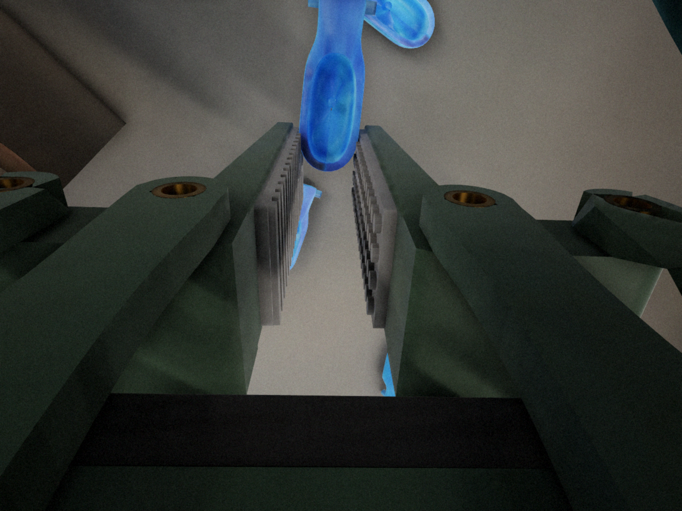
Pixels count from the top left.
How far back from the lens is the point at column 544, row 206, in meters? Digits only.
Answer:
0.203
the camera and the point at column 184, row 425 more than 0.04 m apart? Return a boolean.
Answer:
False
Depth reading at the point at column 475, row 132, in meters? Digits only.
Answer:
0.177
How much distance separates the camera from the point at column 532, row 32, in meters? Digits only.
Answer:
0.162
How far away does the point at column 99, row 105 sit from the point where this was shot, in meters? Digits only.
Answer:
0.135
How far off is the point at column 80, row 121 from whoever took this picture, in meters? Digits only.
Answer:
0.113
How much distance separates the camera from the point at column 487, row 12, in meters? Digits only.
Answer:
0.155
